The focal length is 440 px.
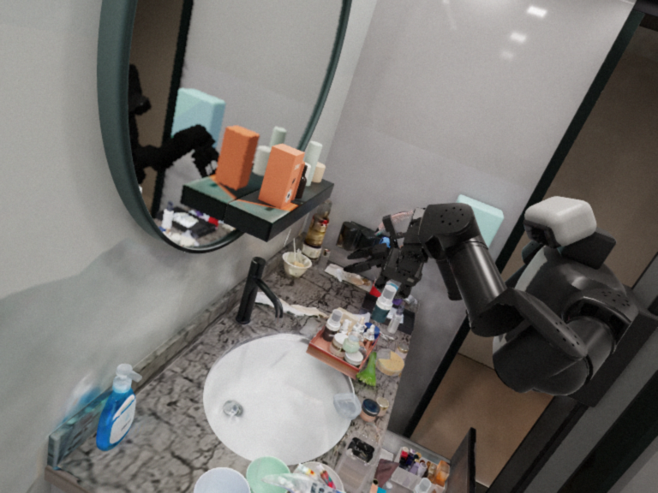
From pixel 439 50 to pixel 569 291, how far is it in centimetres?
90.0

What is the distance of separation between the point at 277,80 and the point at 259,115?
0.087 meters

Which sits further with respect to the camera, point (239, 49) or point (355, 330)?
point (355, 330)

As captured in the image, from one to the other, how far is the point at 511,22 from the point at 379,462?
140.6cm

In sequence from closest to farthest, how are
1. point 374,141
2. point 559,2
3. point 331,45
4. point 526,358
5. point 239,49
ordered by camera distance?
point 526,358 < point 239,49 < point 331,45 < point 559,2 < point 374,141

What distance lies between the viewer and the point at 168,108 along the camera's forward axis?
2.049 ft

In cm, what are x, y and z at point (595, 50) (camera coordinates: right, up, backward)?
(80.0, 58.8, -131.1)

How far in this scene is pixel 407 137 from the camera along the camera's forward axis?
1555mm

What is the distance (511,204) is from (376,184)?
0.480 meters

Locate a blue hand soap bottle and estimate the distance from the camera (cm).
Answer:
(119, 415), 78.3 cm

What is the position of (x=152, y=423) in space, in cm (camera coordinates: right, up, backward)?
(-35.9, -35.9, -88.4)

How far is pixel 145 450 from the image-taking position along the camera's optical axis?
0.829m

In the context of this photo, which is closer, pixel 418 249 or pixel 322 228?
pixel 418 249

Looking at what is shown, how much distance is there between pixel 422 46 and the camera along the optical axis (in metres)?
1.448

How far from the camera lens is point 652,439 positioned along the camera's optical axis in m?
1.621

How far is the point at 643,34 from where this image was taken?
1.808 m

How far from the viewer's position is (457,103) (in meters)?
1.471

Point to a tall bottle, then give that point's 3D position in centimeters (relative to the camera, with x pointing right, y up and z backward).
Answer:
(318, 218), at (-4.1, 10.7, -167.0)

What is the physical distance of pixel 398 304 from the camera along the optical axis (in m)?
1.629
